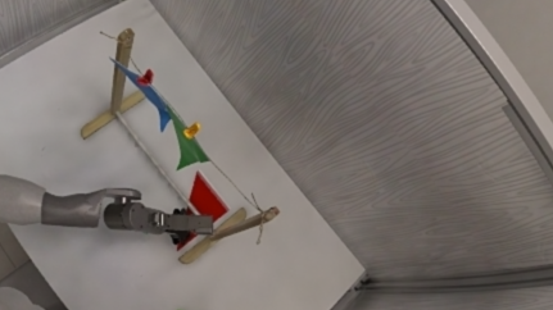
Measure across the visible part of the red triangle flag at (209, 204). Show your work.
Real span ≈ 11.3 cm
Edge pixels: (193, 184), (220, 217)
Span in the image = sqrt((220 - 193)^2 + (217 - 184)^2) = 43 px
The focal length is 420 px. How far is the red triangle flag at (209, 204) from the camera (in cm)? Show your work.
Distance = focal length * real span / span in the image = 420 * 11.3 / 43 = 110.4 cm
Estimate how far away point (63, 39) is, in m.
1.110
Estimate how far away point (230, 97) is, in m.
1.209
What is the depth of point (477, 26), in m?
0.558
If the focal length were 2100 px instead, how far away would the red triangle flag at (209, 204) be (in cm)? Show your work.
Distance = focal length * real span / span in the image = 2100 * 11.3 / 43 = 551.9 cm
